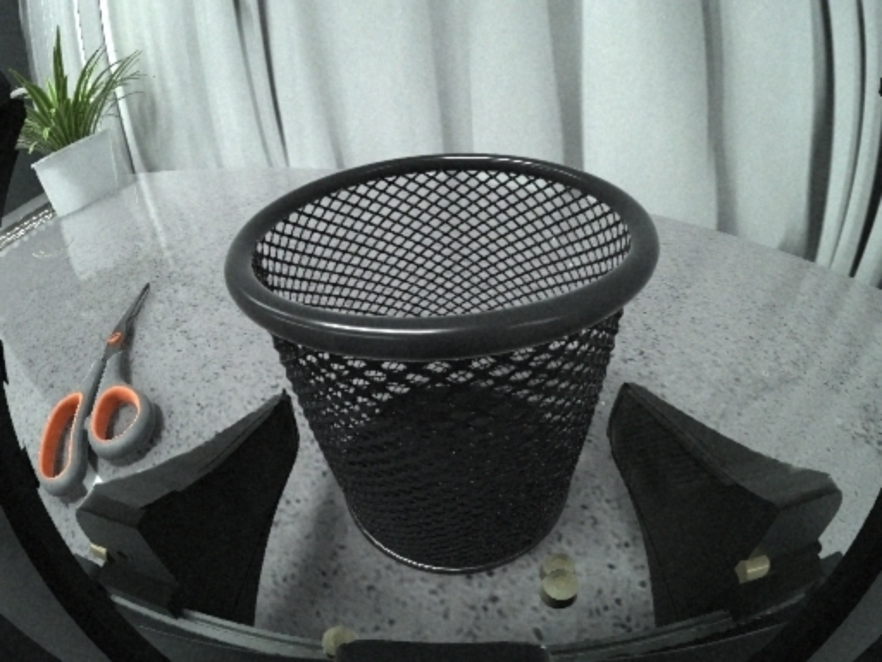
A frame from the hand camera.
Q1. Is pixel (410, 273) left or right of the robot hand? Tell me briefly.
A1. Left, that's it.

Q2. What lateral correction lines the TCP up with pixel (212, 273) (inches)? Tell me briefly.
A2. Should be 7.4 inches to the left.

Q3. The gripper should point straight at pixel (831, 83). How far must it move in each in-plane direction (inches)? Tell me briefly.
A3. Shift it 12.8 inches to the right and 7.3 inches up.

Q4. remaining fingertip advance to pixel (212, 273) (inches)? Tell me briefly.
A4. Around 6.7 inches forward.

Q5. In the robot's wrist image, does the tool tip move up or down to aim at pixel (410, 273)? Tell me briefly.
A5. Camera frame says up.

